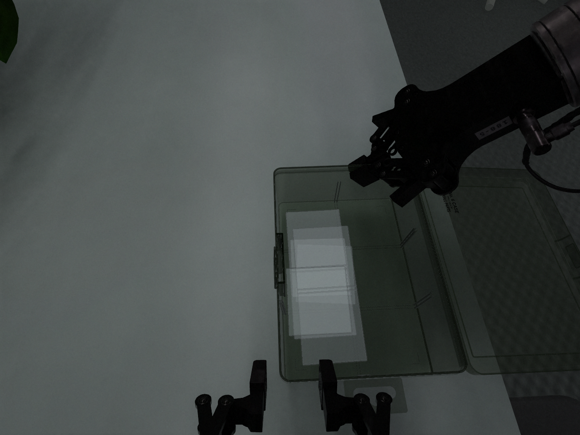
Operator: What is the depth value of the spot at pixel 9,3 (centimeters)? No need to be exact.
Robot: 31 cm
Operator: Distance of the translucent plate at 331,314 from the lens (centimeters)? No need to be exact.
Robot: 26 cm
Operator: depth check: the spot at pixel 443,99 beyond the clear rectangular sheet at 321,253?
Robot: no
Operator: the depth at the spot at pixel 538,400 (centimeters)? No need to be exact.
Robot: 68 cm
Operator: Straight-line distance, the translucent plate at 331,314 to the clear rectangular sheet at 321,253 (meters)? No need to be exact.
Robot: 0.05 m
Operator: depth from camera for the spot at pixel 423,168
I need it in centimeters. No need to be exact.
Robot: 23 cm
